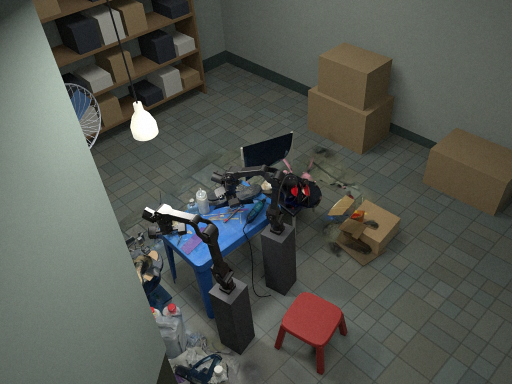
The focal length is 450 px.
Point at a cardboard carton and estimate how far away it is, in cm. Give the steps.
Position in the image: (380, 224)
Edge pixels: (359, 244), (381, 207)
Apparent size = √((381 - 359)² + (244 - 207)²) = 43 px
Real size ≈ 30.5 cm
Depth = focal length · real size / apparent size = 450 · 30.5 / 43 = 319.2 cm
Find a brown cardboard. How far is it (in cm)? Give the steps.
Position in the image: (360, 252)
Edge pixels: (335, 242), (375, 257)
Apparent size = √((375 - 335)² + (257 - 242)²) = 43 px
Real size ≈ 28.2 cm
Depth = focal length · real size / apparent size = 450 · 28.2 / 43 = 295.1 cm
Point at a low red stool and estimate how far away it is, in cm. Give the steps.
Position in the image: (304, 319)
Edge pixels: (284, 314), (329, 340)
Apparent size = √((329 - 284)² + (340 - 314)²) = 52 px
Real size ≈ 26.6 cm
Depth = focal length · real size / apparent size = 450 · 26.6 / 52 = 230.2 cm
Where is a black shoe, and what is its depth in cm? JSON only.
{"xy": [291, 200], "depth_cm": 287.0}
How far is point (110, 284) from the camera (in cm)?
114.1
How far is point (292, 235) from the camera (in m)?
2.54
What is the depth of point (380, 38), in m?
3.56
